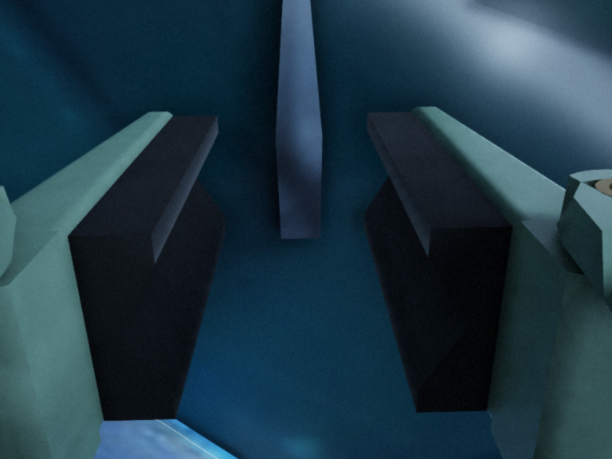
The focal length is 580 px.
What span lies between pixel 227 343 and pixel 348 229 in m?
0.040

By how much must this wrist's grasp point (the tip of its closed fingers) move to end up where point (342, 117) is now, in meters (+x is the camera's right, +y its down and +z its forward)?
(0.009, -0.013, 0.013)

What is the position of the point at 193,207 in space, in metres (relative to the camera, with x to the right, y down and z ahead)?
(-0.018, -0.004, 0.092)

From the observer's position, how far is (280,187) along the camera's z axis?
0.377 feet

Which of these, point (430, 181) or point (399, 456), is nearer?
point (430, 181)

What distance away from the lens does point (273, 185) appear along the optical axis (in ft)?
0.392

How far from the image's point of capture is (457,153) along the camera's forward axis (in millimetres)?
73

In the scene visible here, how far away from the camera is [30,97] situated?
0.112m

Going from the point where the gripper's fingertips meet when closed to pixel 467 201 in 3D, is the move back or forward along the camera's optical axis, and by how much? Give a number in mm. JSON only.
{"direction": "back", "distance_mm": 42}

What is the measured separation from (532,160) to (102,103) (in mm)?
87

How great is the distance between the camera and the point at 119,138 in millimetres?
80

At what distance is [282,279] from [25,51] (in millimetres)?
68

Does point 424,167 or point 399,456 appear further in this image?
point 399,456

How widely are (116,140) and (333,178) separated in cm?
5.1

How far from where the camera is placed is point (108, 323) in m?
0.056

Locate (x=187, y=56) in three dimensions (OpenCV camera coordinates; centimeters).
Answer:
(-2.2, -3.3, 10.9)

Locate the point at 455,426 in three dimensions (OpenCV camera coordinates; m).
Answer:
(0.038, 0.050, 0.146)

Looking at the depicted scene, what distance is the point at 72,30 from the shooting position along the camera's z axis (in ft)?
0.351

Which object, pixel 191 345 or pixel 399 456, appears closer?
pixel 191 345

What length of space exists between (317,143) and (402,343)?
5.3 centimetres

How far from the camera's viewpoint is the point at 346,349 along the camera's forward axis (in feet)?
0.447

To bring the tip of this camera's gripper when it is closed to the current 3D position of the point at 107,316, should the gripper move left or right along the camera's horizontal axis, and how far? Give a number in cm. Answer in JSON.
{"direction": "left", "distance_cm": 1.7}

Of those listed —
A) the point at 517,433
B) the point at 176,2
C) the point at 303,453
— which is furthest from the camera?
the point at 303,453

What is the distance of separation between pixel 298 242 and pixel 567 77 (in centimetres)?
6.3

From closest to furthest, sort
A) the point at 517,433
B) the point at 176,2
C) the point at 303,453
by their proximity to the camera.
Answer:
1. the point at 517,433
2. the point at 176,2
3. the point at 303,453

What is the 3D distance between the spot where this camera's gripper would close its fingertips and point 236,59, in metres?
0.027

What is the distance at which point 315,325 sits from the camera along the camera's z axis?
13.3 cm
